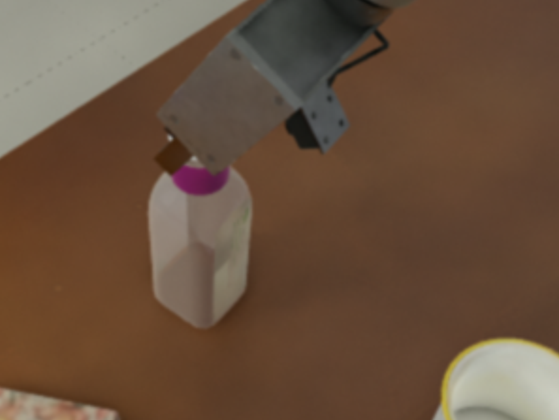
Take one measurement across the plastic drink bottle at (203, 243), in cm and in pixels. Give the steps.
True size ≈ 7.1 cm
Edge pixels: (151, 243), (248, 243)
Apparent size = 248 − 151 = 97 px
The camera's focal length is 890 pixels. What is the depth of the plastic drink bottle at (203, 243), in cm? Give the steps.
Distance = focal length × true size ÷ apparent size = 890 × 7.1 ÷ 97 = 65.1 cm
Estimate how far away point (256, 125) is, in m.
0.401
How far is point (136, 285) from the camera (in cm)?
72.7
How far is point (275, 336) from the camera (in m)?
0.696
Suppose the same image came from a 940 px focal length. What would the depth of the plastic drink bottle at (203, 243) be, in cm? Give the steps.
Distance = focal length × true size ÷ apparent size = 940 × 7.1 ÷ 97 = 68.8 cm
